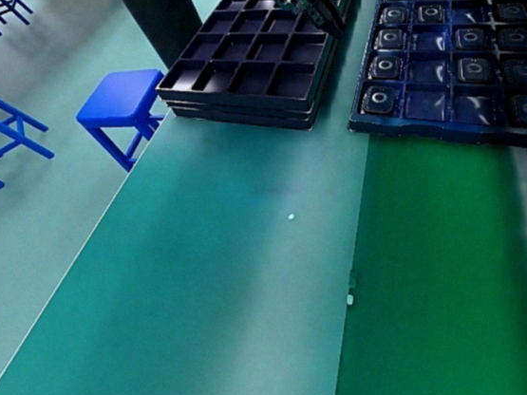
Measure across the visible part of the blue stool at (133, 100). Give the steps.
True span ≈ 39.7 cm
Opposite edges: (101, 145), (157, 69)
Span in pixels = √((157 − 101)² + (145 − 69)²) = 94 px
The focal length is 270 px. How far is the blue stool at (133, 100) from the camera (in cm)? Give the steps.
Depth = focal length × true span / span in pixels = 270 × 39.7 / 94 = 114.0 cm
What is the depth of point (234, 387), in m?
0.255
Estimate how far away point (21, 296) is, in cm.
118.0
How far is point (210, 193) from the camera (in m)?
0.380
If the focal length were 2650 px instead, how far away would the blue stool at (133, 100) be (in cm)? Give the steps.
Depth = focal length × true span / span in pixels = 2650 × 39.7 / 94 = 1119.2 cm
